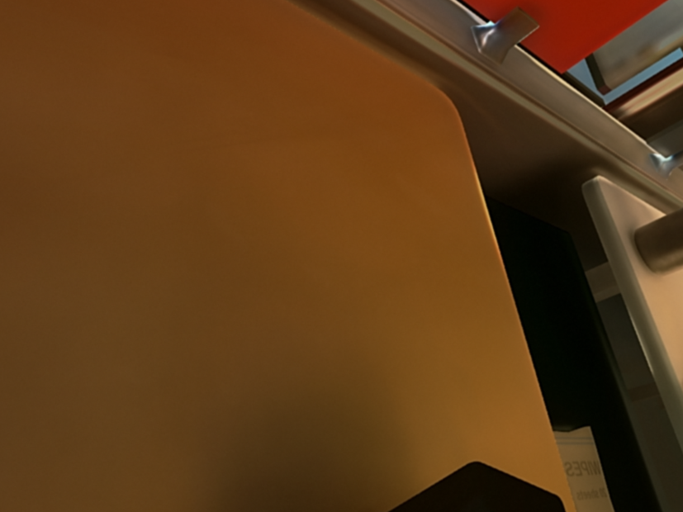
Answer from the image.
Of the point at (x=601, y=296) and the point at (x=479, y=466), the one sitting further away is the point at (x=601, y=296).
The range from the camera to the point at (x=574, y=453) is 79.2 centimetres.
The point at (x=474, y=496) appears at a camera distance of 30.6 centimetres.
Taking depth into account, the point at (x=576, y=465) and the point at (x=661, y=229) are 36.5 centimetres apart.
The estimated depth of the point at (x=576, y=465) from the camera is 78.2 centimetres.
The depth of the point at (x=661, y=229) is 87.5 centimetres.
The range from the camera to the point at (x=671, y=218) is 87.1 centimetres.
